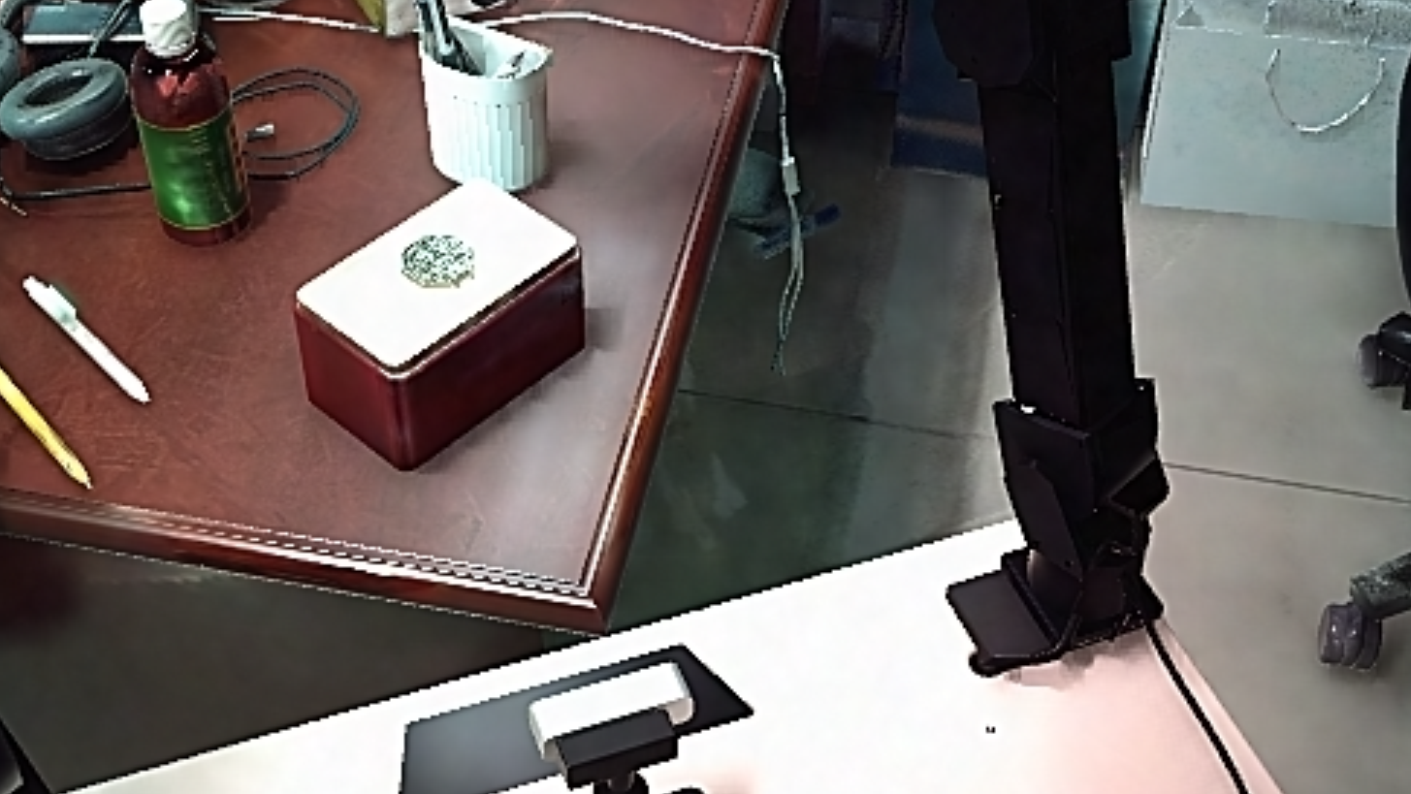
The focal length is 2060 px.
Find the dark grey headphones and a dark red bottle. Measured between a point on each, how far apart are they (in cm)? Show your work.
Dark grey headphones: pixel (74, 103), depth ≈ 137.4 cm
Dark red bottle: pixel (164, 111), depth ≈ 127.7 cm
Difference across the image ≈ 8.4 cm
Depth difference = 137.4 - 127.7 = 9.7 cm
Total distance = √(difference across the image² + depth difference²) = √(8.4² + 9.7²) = 12.8 cm
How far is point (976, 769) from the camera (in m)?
1.092
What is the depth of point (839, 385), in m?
2.240
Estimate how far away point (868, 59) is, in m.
2.636
